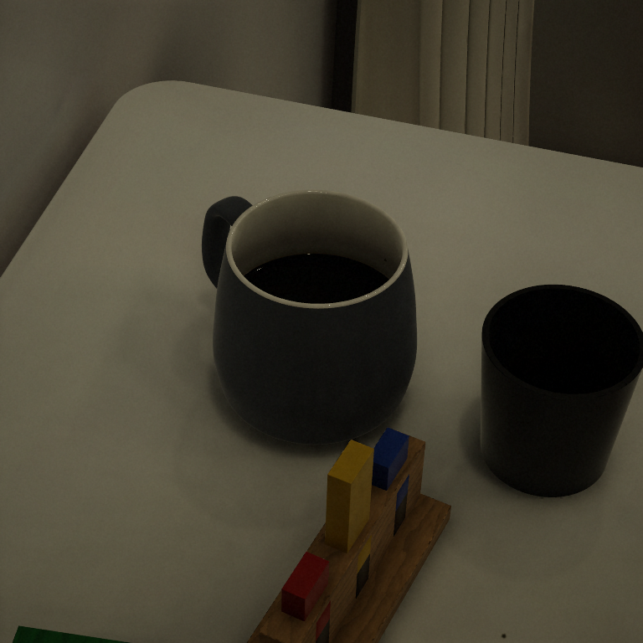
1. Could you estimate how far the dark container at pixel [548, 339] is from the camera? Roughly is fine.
69cm
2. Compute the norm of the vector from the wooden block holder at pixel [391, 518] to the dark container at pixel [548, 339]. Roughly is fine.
12cm
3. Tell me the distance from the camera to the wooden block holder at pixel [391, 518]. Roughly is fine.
63cm
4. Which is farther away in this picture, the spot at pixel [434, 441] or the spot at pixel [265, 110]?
the spot at pixel [265, 110]
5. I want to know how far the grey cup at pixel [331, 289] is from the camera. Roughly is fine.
71cm
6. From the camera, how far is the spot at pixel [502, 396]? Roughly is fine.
65cm
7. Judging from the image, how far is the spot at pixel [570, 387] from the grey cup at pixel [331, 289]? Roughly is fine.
12cm
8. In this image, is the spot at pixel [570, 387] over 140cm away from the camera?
no
